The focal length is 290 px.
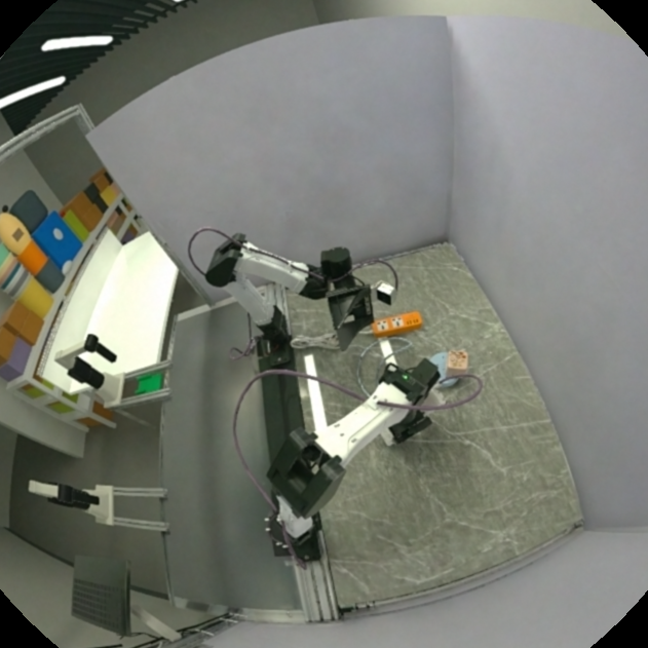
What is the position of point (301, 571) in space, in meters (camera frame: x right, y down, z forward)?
(-0.060, 0.654, 0.565)

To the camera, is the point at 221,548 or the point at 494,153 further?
the point at 221,548

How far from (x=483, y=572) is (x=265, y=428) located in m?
0.761

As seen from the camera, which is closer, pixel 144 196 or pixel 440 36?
pixel 440 36

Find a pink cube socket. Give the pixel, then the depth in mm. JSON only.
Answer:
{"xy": [460, 364], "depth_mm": 715}

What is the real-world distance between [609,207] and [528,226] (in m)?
0.278

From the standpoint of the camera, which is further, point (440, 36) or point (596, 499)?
point (440, 36)

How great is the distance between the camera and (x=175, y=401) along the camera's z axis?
3.165 feet

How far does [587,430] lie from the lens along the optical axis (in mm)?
464

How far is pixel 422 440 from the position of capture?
0.712 m

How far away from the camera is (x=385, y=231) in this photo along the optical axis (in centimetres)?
106.0

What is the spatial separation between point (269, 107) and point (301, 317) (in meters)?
0.710

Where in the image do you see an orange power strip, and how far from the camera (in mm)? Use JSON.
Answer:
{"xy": [378, 332], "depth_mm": 900}

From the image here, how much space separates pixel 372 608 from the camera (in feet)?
1.574

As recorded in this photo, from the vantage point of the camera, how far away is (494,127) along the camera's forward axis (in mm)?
531

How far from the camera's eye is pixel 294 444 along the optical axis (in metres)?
0.367

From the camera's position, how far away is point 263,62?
1.646 feet

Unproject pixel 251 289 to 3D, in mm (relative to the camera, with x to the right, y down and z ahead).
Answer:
(-200, -96, 772)

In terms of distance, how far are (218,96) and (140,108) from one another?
0.723 ft
